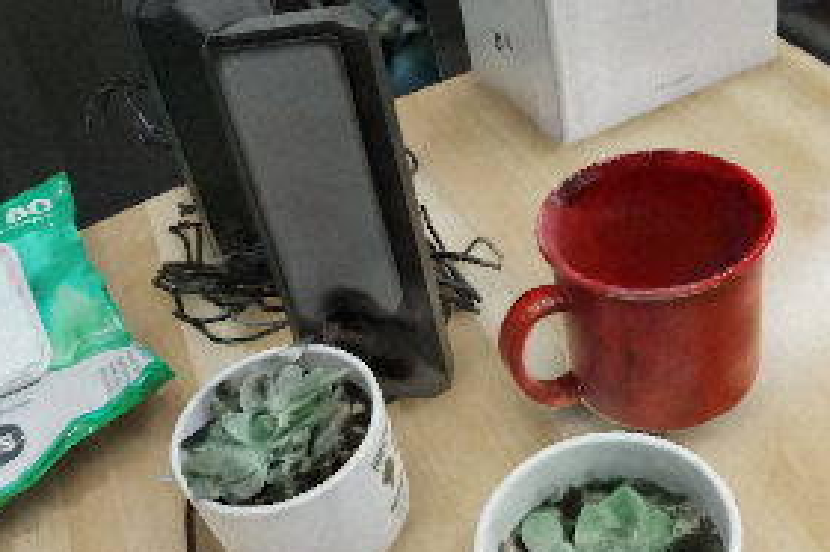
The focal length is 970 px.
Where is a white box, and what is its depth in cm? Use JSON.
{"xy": [591, 10], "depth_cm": 49.9}
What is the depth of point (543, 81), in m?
0.526
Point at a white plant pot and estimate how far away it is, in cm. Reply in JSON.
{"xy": [579, 529], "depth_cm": 29.5}
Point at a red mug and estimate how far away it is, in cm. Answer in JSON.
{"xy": [662, 339], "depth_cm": 34.4}
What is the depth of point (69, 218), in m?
0.515
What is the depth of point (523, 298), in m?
0.351
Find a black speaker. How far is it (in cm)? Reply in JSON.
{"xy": [333, 102], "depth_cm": 32.6}
